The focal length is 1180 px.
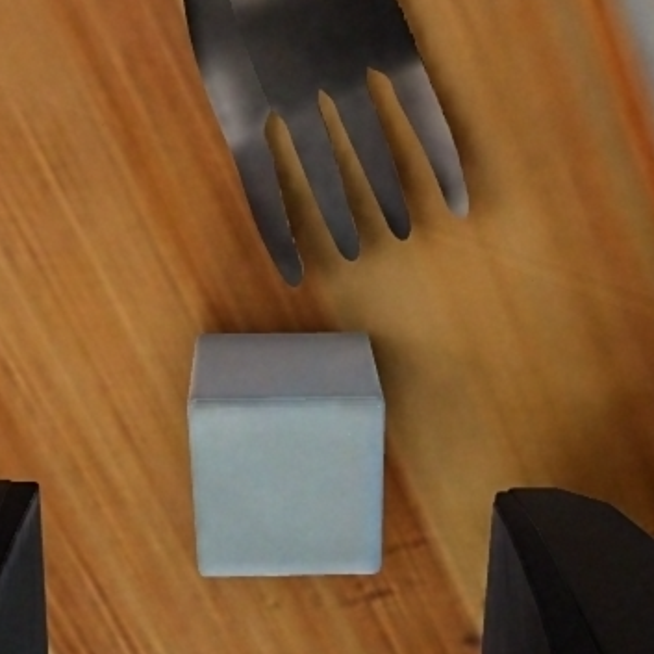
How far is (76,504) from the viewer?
0.170 metres

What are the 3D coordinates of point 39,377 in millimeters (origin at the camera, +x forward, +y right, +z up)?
(162, -40, -7)

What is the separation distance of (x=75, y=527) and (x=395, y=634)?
0.168 ft

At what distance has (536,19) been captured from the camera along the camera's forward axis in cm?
14.9

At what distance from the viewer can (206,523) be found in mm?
145

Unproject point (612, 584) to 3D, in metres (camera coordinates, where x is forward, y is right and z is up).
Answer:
(0.100, 0.024, -0.022)

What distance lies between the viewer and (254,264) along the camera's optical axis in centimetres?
15.8

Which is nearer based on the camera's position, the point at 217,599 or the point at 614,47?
the point at 614,47

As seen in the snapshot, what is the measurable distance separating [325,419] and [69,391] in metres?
0.043

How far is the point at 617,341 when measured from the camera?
0.540 feet

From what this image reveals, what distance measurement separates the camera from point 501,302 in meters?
0.162

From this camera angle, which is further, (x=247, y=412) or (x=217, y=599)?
(x=217, y=599)

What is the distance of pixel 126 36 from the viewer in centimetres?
14.7

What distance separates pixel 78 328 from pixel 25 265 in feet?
0.037

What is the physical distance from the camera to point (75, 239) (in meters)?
0.156
